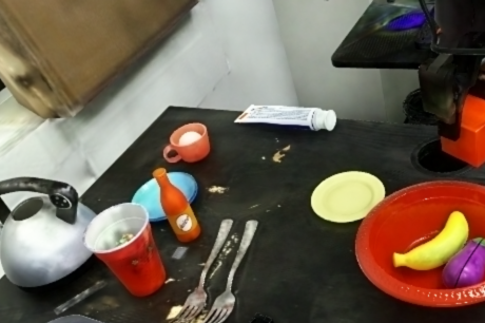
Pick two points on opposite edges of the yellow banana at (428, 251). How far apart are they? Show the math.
Real span ≈ 8.1 cm
Edges: (407, 267), (467, 224)
Apparent span = √((467 − 407)² + (267 − 224)²) = 74 px
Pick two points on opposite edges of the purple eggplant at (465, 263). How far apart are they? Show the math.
Real span ≈ 3.4 cm
Edges: (456, 254), (482, 279)
Apparent span = √((482 − 456)² + (279 − 254)²) = 36 px
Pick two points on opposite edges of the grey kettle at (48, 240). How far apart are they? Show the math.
Real span ≈ 15.6 cm
Edges: (2, 180), (77, 279)
Apparent span = √((77 − 2)² + (279 − 180)²) = 124 px
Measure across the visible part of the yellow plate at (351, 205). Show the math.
Real span ≈ 9.5 cm
Edges: (311, 202), (384, 191)
Apparent span = √((384 − 311)² + (202 − 191)²) = 74 px
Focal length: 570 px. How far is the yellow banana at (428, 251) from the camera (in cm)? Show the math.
Depth = focal length × real span ÷ apparent span = 570 × 8.1 ÷ 74 = 62.4 cm
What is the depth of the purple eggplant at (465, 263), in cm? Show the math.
Depth = focal length × real span ÷ apparent span = 570 × 3.4 ÷ 36 = 53.8 cm
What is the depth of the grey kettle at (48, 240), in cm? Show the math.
Depth = focal length × real span ÷ apparent span = 570 × 15.6 ÷ 124 = 71.7 cm
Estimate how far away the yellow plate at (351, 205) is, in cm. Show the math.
Depth = focal length × real span ÷ apparent span = 570 × 9.5 ÷ 74 = 73.2 cm
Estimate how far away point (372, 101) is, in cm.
192.3
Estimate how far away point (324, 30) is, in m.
1.821
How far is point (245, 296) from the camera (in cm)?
66.4
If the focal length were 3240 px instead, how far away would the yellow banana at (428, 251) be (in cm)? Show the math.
Depth = focal length × real span ÷ apparent span = 3240 × 8.1 ÷ 74 = 354.6 cm
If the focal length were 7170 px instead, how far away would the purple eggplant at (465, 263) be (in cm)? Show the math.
Depth = focal length × real span ÷ apparent span = 7170 × 3.4 ÷ 36 = 677.2 cm
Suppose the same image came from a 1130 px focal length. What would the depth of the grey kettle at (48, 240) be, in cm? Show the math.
Depth = focal length × real span ÷ apparent span = 1130 × 15.6 ÷ 124 = 142.2 cm
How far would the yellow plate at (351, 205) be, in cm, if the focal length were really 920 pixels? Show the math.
Depth = focal length × real span ÷ apparent span = 920 × 9.5 ÷ 74 = 118.1 cm
